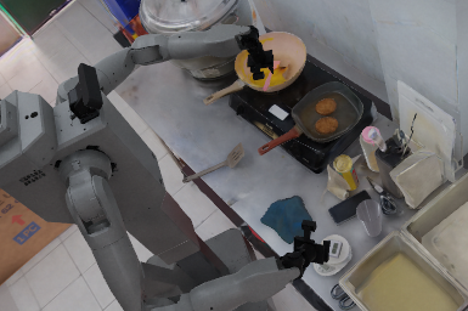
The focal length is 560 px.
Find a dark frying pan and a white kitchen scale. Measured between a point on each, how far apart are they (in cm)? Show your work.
Dark frying pan: at (306, 105), depth ≈ 223.3 cm
White kitchen scale: at (344, 254), depth ≈ 195.1 cm
Offset across the image ≈ 54.8 cm
Depth offset = 223.3 - 195.1 = 28.2 cm
Distance = sqrt(offset across the image^2 + depth offset^2) = sqrt(54.8^2 + 28.2^2) = 61.6 cm
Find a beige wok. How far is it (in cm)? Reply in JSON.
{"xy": [287, 45], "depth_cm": 241.0}
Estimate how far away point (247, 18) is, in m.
2.510
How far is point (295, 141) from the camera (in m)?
2.202
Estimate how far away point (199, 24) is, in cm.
232.5
